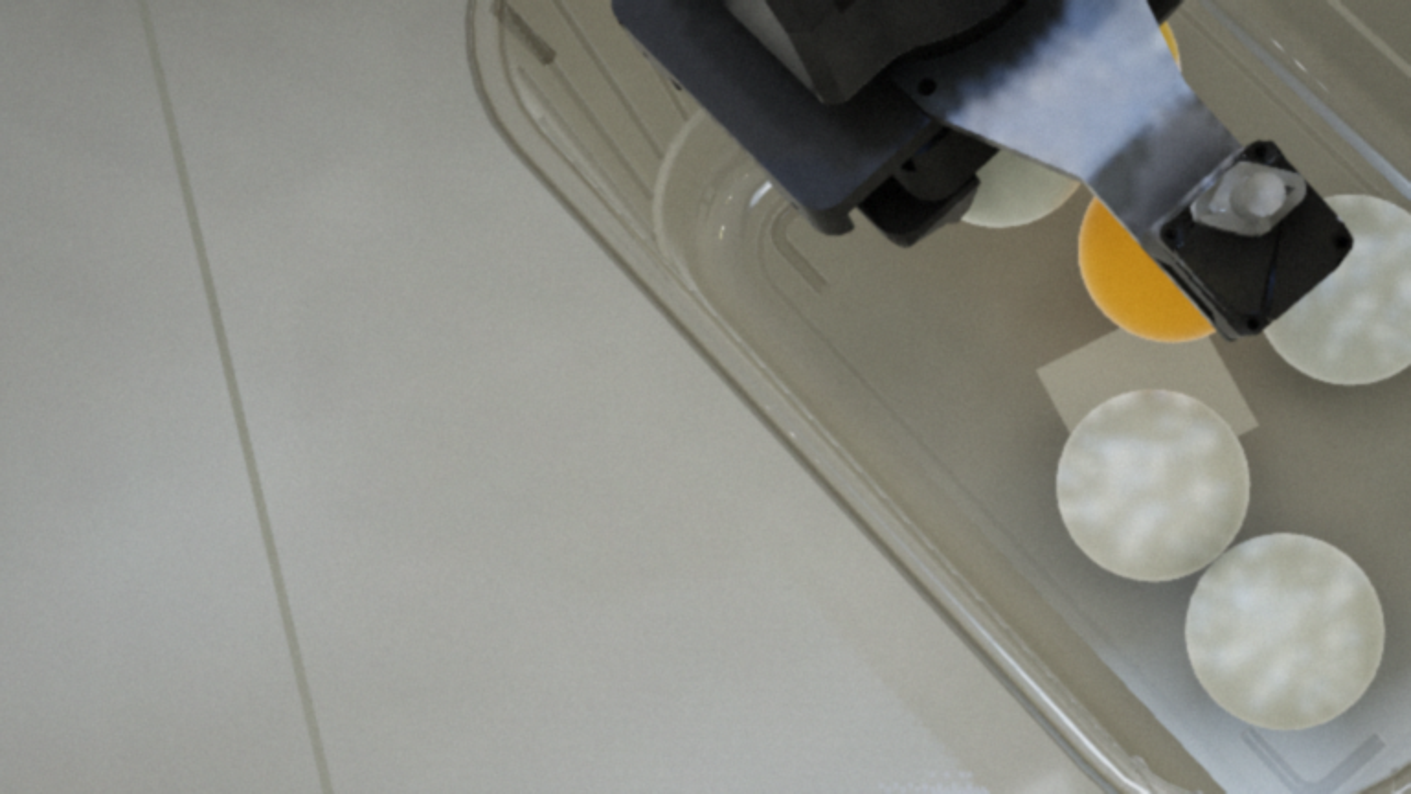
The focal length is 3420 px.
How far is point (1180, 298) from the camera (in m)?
0.723
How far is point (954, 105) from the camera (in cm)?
61.6
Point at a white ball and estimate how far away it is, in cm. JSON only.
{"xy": [1128, 458], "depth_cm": 70.6}
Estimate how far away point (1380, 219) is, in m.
0.716
